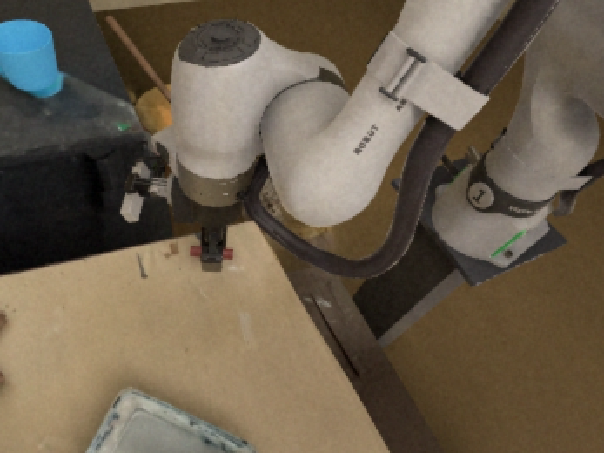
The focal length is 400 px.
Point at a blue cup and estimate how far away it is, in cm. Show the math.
Pixel: (23, 63)
Edge pixels: (15, 21), (27, 90)
Span in pixels = √((27 - 15)² + (90 - 21)²) = 70 px
Actual span ≈ 14.8 cm
Depth = focal length × actual span / span in pixels = 400 × 14.8 / 70 = 84.6 cm
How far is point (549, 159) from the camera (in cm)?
52.3
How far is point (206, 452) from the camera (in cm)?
47.9
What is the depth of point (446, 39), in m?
0.25
